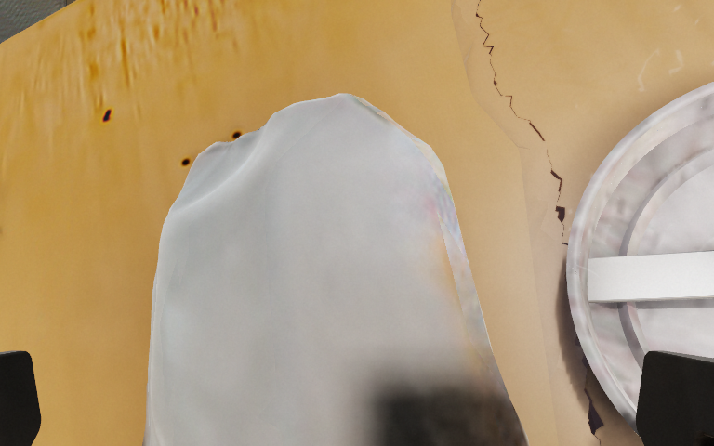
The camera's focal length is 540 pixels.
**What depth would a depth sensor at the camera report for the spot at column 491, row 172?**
about 15.9 centimeters

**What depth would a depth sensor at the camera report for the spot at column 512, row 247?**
about 14.9 centimeters

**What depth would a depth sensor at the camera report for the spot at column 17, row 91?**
about 25.1 centimeters

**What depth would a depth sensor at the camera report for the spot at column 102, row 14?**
about 25.1 centimeters

